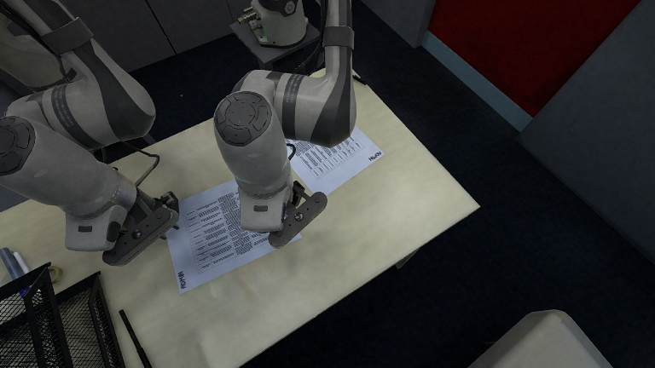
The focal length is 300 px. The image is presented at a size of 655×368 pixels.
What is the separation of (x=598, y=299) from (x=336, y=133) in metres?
1.57

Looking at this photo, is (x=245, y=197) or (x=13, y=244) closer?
(x=245, y=197)

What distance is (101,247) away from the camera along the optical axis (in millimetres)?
438

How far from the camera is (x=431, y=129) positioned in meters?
1.73

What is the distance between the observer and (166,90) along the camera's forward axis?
1.91 m

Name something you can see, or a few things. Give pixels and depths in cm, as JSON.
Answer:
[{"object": "black pen", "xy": [130, 330], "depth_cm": 58.6}, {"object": "blue capped marker", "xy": [5, 253], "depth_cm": 65.5}]

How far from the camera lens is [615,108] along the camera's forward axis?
119.7cm

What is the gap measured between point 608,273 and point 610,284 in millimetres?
50

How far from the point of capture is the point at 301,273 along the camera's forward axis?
640 millimetres

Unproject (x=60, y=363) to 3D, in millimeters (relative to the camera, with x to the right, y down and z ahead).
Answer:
(-411, 277, 456)

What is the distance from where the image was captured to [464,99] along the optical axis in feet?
5.99

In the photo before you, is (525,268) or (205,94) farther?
(205,94)

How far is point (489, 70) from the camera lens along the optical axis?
1.69 metres

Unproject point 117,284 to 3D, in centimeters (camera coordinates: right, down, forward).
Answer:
(-45.3, 21.8, 63.5)

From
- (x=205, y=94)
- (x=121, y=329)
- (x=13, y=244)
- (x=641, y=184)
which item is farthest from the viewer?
(x=205, y=94)

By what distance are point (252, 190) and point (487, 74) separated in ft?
5.83

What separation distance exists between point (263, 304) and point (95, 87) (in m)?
0.47

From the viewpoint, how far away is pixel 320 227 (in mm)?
687
